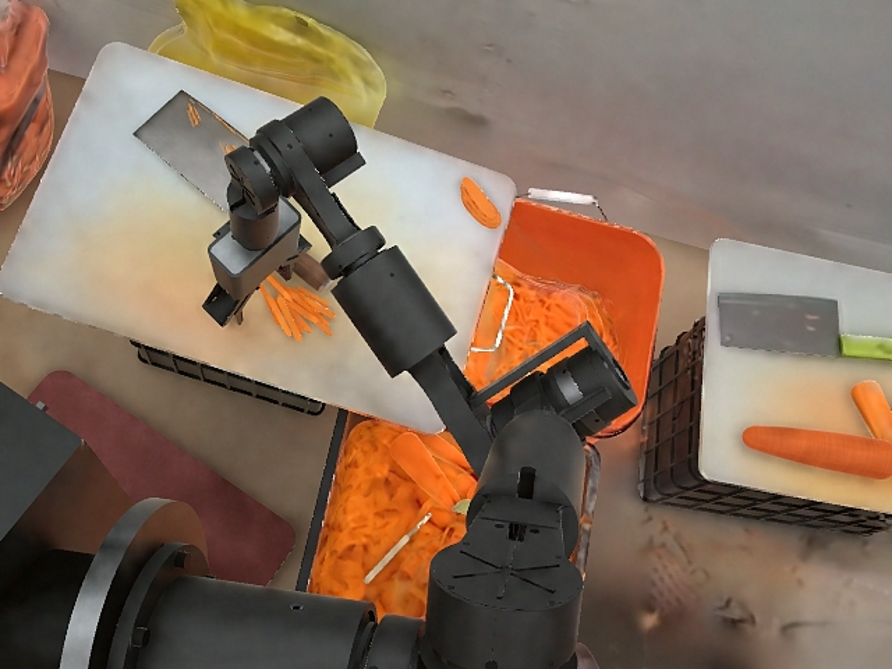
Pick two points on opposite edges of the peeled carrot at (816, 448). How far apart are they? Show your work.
True size: about 4.8 cm
Endpoints: (814, 466), (820, 430)
Size in pixels = sqrt((820 - 814)^2 + (466 - 430)^2) = 36 px
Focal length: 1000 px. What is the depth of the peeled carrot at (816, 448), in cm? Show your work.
Depth = focal length * true size / size in pixels = 1000 * 4.8 / 36 = 133.3 cm
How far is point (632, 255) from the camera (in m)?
1.511
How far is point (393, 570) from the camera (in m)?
1.329
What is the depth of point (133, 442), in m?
1.547
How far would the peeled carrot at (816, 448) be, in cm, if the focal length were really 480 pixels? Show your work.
Depth = focal length * true size / size in pixels = 480 * 4.8 / 36 = 64.0 cm
